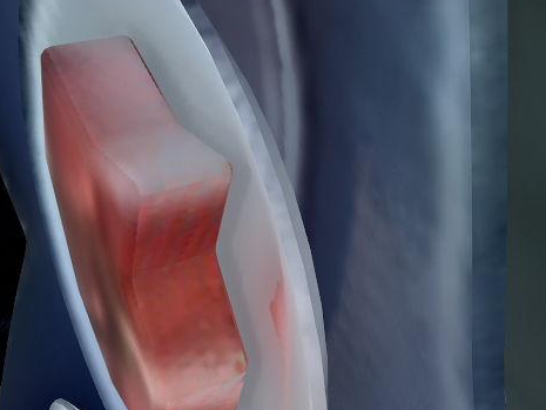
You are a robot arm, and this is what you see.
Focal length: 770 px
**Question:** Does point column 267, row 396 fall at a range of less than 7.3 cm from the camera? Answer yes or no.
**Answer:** No

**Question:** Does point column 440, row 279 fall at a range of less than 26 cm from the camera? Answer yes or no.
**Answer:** Yes

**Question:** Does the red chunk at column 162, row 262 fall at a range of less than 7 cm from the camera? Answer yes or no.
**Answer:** No

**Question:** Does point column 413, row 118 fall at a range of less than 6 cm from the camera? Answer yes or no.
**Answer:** No

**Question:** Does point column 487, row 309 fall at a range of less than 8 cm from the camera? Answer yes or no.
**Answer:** No

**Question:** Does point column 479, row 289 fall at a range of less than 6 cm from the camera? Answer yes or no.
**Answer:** No

